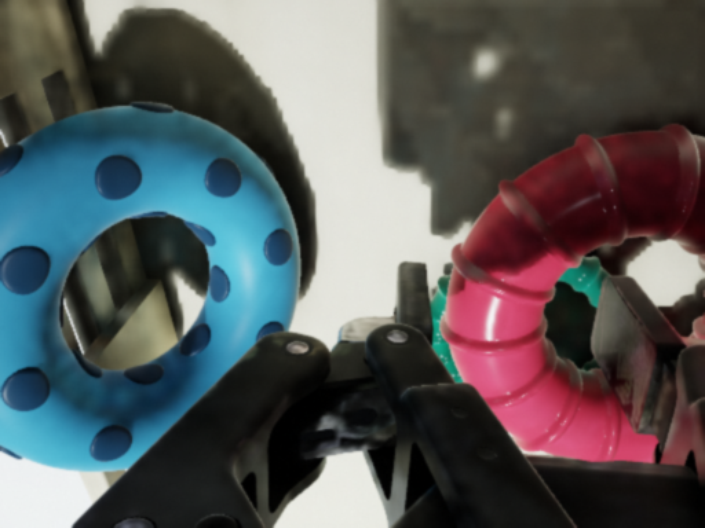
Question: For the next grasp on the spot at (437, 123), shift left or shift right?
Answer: left

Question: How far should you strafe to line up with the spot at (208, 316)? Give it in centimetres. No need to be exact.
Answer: left by 8

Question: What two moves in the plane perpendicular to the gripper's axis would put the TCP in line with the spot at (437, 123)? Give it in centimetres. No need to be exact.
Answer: left by 2; up by 4

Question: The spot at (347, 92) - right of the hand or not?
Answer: no

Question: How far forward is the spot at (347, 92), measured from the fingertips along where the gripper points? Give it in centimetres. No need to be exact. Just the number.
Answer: 3

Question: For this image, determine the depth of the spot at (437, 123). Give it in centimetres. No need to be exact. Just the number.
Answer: 18

